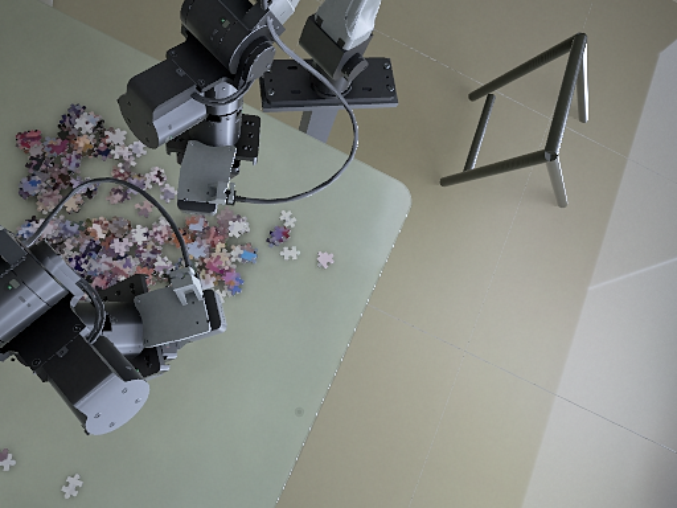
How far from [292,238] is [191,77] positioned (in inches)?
12.84

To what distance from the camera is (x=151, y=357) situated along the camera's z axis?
567 mm

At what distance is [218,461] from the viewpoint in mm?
732

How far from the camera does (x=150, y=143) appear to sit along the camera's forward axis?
56.4 centimetres

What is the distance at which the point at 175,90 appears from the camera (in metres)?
0.53

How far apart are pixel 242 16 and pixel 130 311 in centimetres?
29.1

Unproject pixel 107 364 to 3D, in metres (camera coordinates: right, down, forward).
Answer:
(-0.180, 0.086, 0.457)

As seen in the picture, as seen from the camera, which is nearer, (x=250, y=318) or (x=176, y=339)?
(x=176, y=339)

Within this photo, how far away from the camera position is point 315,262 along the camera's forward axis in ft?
2.69

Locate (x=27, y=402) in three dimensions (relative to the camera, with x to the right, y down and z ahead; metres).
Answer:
(-0.377, 0.180, 0.709)

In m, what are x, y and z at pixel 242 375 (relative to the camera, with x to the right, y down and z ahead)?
(-0.125, 0.158, 0.764)

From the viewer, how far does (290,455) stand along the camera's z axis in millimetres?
749

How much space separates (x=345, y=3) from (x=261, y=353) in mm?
449

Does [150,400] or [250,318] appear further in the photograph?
[250,318]

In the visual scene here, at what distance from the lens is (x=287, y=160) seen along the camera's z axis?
0.85 m

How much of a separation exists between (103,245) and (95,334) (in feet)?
1.06

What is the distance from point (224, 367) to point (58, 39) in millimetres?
523

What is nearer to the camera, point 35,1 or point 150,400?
point 150,400

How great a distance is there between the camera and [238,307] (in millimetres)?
786

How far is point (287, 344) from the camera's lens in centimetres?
78.5

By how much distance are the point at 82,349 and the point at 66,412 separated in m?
0.32

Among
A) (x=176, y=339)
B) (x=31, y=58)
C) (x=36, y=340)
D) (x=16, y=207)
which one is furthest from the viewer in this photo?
(x=31, y=58)

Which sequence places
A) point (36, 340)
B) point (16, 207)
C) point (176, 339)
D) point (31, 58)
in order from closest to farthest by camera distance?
point (36, 340)
point (176, 339)
point (16, 207)
point (31, 58)
